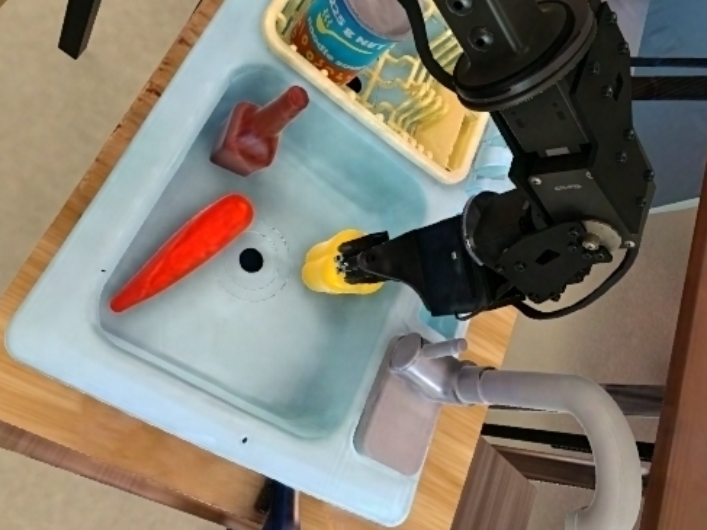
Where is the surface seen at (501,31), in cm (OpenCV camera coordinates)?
(4.5, -7.2, 18.3)

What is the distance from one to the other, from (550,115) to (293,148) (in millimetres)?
273

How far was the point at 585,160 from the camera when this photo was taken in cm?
21.3

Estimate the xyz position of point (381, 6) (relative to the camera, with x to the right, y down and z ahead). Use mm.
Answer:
(18, -173, 400)

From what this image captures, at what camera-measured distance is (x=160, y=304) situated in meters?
0.389

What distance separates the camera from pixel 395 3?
0.407 metres

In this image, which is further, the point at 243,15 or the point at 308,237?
the point at 308,237

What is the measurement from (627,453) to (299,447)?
0.182 m

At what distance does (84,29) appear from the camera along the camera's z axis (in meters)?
0.985

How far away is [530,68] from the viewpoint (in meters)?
0.182

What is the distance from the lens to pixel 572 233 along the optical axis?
0.760 feet

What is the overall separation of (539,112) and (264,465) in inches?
9.82

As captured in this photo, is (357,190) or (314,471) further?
(357,190)

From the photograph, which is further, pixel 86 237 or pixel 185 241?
pixel 185 241

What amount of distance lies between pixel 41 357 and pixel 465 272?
215 mm

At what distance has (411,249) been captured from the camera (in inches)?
12.81

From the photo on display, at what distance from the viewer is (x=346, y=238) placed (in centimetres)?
40.2
